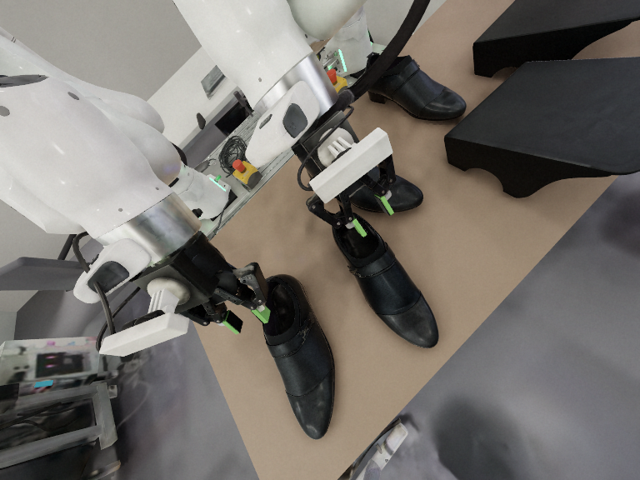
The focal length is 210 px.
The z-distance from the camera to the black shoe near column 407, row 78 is 493 millimeters.
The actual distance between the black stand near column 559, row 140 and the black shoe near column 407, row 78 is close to 326 millimeters.
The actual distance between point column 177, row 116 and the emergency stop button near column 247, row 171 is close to 650 millimeters.
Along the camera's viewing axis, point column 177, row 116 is 1093 millimeters out.
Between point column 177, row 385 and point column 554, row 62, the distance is 2257 millimeters.
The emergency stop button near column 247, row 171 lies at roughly 812 millimeters from the camera.
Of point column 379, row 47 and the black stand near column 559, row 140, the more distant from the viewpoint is point column 379, row 47.
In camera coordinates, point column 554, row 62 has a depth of 385 millimeters.
